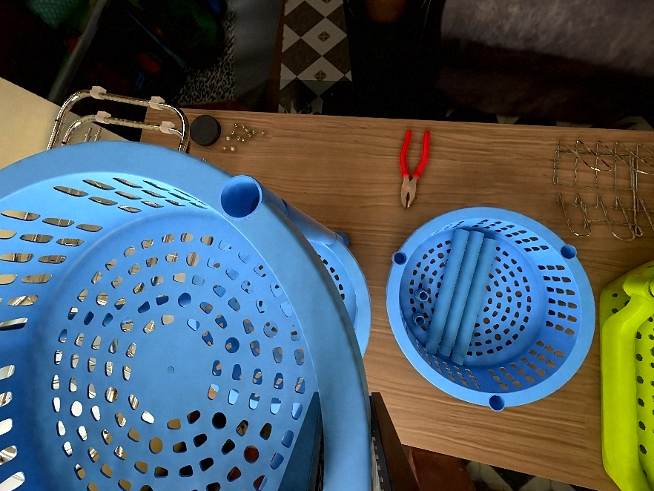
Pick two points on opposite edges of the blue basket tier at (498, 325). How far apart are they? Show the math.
Physical span: about 29.2 cm
Edge pixels: (452, 210), (529, 402)
Span in the image = sqrt((529 - 452)^2 + (402 - 210)^2) = 207 px
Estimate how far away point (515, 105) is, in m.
0.922
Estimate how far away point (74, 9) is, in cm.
89.8
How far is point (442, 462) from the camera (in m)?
0.950
